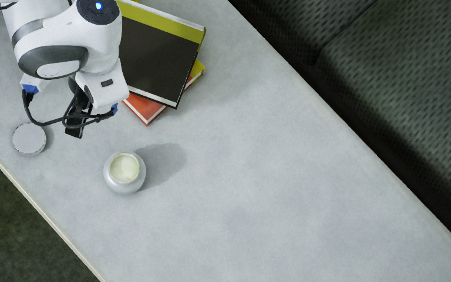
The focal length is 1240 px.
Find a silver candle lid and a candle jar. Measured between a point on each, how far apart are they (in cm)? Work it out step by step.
Silver candle lid: pixel (33, 136), depth ≈ 236.4 cm
Candle jar: pixel (120, 177), depth ≈ 231.6 cm
Difference in the image plane ≈ 18.6 cm
Depth difference = 236.4 - 231.6 = 4.8 cm
Total distance = √(difference in the image plane² + depth difference²) = √(18.6² + 4.8²) = 19.2 cm
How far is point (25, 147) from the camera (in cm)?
235.7
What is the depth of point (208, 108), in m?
2.41
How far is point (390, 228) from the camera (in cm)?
236.7
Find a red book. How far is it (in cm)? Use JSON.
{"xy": [145, 108], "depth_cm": 235.9}
